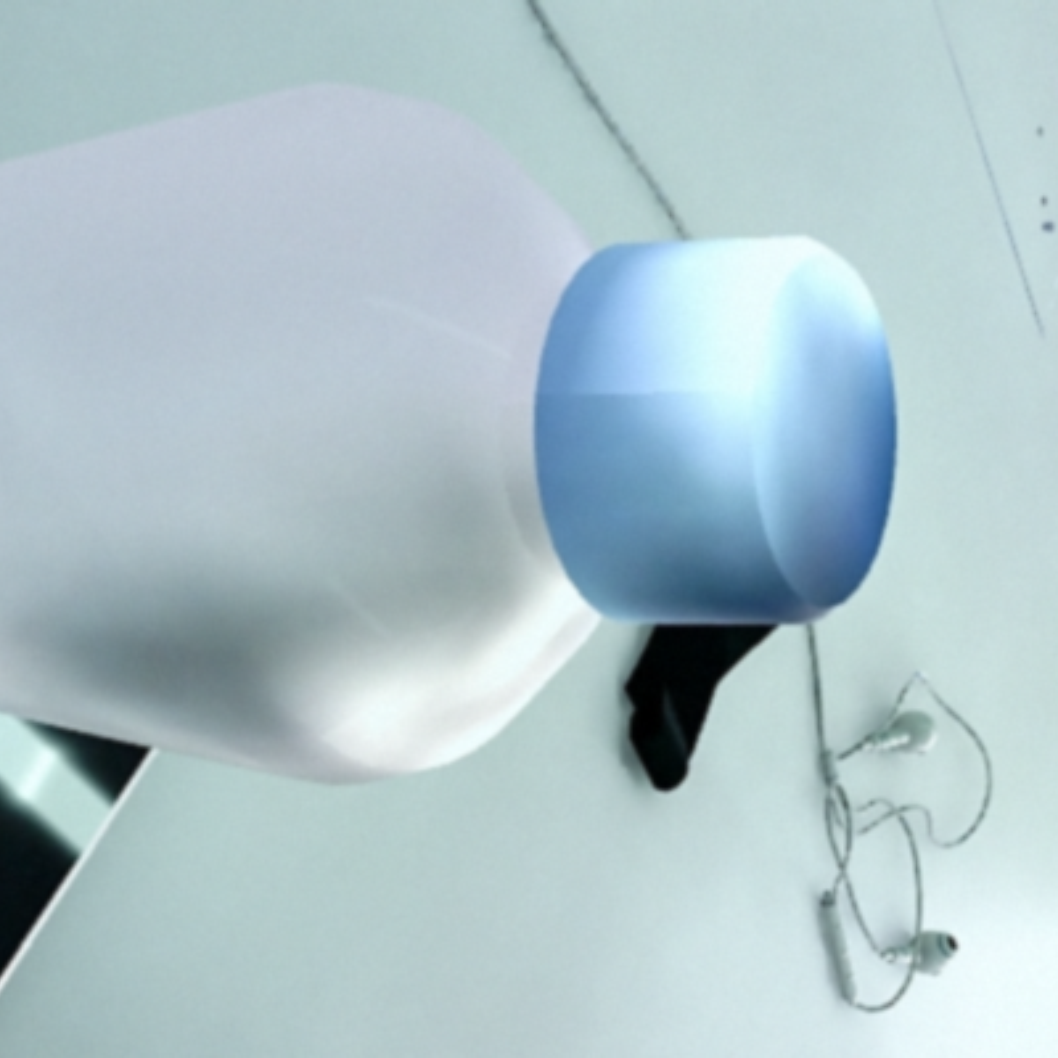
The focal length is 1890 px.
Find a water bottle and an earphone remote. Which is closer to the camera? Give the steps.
Water bottle: at (247, 408), depth ≈ 15.0 cm
Earphone remote: at (837, 927), depth ≈ 55.6 cm
Compare the depths: 15.0 < 55.6
Closer to the camera: water bottle
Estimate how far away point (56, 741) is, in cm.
27.8
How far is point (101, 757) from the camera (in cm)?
28.5
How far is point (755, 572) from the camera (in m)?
0.146
